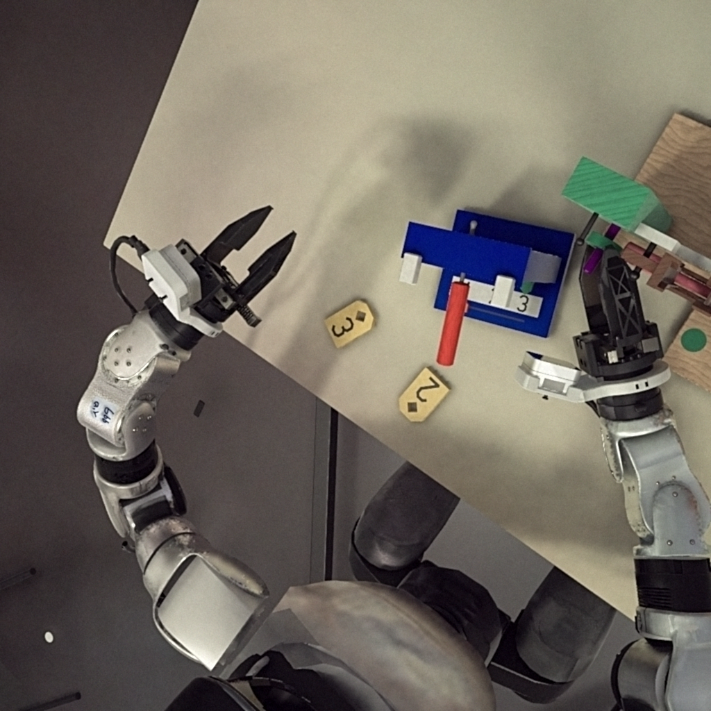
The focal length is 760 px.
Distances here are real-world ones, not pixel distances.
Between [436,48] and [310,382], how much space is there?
15.44 inches

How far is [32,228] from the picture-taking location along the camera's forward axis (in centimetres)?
214.7

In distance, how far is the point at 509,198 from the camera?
2.552 feet

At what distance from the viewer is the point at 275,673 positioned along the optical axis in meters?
0.57

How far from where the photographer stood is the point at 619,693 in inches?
24.22

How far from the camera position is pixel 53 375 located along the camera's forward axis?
2153mm

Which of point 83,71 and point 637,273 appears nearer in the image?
point 637,273

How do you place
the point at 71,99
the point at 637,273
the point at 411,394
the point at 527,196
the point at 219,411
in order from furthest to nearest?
the point at 71,99 → the point at 219,411 → the point at 411,394 → the point at 527,196 → the point at 637,273

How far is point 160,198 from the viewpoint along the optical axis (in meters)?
0.97

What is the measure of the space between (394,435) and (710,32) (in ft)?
1.64

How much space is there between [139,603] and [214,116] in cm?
155.3

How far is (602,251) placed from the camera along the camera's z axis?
0.61 metres

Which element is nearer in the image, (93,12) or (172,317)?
(172,317)

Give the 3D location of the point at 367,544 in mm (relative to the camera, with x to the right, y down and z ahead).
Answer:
(15, 238, 958)

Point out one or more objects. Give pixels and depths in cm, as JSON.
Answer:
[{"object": "brown lattice panel", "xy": [660, 279], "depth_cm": 53.0}]

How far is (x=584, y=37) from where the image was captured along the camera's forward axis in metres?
0.73

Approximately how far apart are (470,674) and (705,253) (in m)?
0.43

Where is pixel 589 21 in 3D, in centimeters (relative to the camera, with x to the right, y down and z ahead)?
(22.5, -32.2, 73.2)
